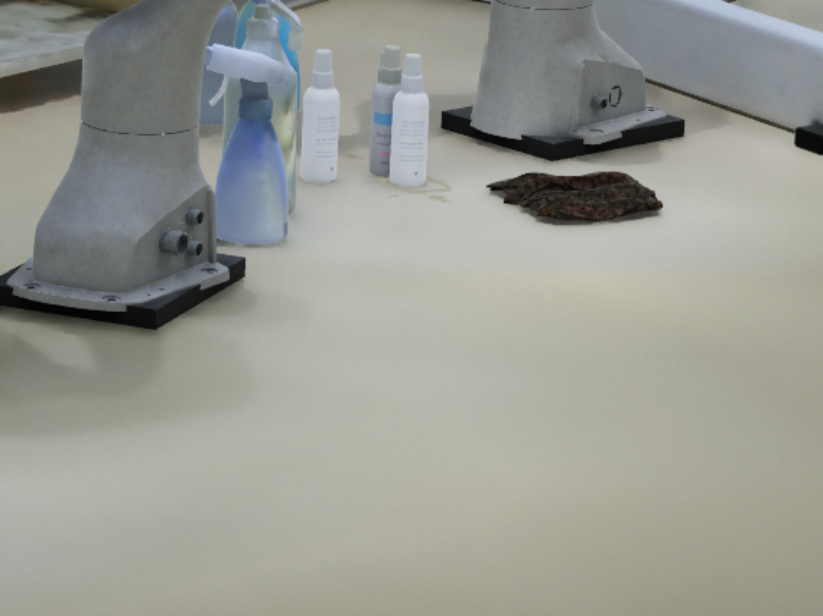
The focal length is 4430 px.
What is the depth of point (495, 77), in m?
4.71
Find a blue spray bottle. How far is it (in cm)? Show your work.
Position in the image: (250, 142)
Edges: (251, 119), (251, 243)
Size in pixels = 243 - 119 = 124 px
Physical size ~ 12.0 cm
Distance = focal length * physical size / size in pixels = 4430 * 12.0 / 124 = 428.7 cm
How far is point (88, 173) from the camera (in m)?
4.05
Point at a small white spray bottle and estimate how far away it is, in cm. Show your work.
Position in the image: (413, 106)
Edges: (407, 186), (411, 92)
Size in pixels = sqrt((411 - 407)**2 + (186 - 92)**2) = 94 px
Physical size ~ 9.7 cm
Distance = focal length * physical size / size in pixels = 4430 * 9.7 / 94 = 457.1 cm
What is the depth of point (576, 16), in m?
4.70
